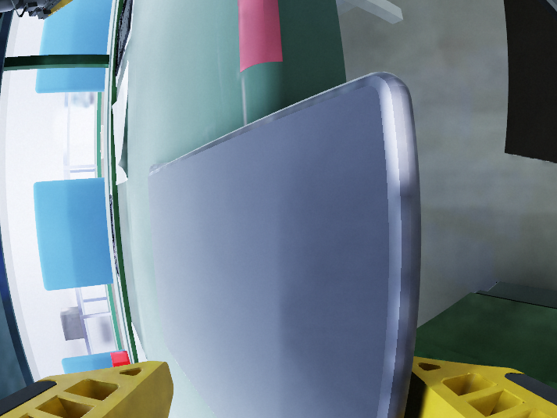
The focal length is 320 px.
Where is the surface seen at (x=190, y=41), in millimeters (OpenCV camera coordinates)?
(-56, -109, 184)

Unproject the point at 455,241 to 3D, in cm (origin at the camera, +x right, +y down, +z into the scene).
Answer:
(45.5, 8.2, 73.5)

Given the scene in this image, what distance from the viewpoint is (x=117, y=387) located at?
0.212 feet

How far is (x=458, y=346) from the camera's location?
36.8 cm

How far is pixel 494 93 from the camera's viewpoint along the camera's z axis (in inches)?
23.83

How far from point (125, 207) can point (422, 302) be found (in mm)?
796

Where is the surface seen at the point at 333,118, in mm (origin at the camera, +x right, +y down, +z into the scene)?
(13, -20, 70)

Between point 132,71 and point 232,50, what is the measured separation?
0.35 m

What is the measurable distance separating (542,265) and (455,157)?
34.1cm

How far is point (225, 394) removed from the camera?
141 mm

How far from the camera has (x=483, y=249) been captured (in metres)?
0.67

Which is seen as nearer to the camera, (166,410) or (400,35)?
(166,410)

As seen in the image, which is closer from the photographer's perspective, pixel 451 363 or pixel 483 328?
pixel 451 363

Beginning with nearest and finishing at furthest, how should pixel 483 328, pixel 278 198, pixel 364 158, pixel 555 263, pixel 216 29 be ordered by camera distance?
pixel 364 158 → pixel 278 198 → pixel 216 29 → pixel 483 328 → pixel 555 263

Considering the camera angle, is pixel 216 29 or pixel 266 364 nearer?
pixel 266 364

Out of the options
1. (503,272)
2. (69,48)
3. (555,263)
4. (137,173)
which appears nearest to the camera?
(137,173)

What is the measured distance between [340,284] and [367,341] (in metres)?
0.01

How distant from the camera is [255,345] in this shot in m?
0.11

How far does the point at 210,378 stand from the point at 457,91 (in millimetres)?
819

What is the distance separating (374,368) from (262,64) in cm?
11.4

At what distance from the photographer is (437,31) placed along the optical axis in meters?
0.70

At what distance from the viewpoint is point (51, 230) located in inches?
51.09

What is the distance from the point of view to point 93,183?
4.636 feet
